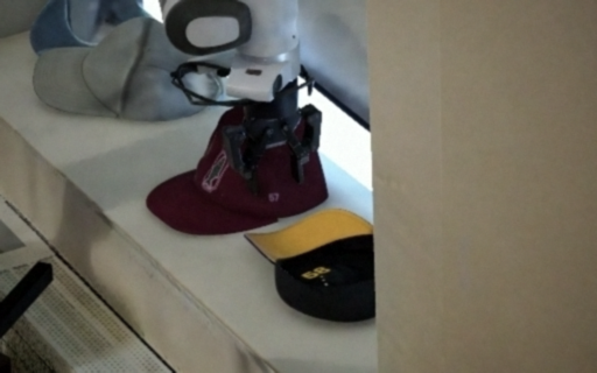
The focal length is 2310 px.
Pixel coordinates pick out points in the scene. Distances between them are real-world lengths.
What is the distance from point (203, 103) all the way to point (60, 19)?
0.692 m

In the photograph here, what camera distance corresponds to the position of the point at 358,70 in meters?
3.305

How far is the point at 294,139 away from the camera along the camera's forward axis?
3.136 m

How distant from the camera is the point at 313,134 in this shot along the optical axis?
3153mm

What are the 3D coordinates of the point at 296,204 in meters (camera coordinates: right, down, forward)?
(-0.002, 0.025, 3.211)

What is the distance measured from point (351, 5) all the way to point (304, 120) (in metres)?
0.200

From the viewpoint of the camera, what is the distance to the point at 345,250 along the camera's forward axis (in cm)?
310.9

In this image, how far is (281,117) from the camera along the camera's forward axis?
10.116 ft

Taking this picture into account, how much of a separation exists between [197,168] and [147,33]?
346 millimetres

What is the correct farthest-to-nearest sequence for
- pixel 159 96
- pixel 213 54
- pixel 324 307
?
pixel 159 96
pixel 213 54
pixel 324 307

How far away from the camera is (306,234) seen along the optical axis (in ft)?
10.282

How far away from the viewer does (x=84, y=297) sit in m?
3.353

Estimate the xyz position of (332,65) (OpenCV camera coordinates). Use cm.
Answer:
(5.0, -17.6, 337.2)

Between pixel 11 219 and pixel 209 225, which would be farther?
pixel 11 219

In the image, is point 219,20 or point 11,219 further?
point 11,219

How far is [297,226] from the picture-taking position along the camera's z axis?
315.3 centimetres

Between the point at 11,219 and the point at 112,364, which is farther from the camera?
the point at 11,219

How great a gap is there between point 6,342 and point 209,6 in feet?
2.340

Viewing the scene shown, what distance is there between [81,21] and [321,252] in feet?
2.569

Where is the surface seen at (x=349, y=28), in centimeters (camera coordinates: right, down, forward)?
(7.2, -22.5, 328.5)

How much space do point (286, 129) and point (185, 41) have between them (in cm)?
21.6

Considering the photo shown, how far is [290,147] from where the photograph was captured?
3174 millimetres

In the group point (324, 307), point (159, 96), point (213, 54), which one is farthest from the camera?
point (159, 96)
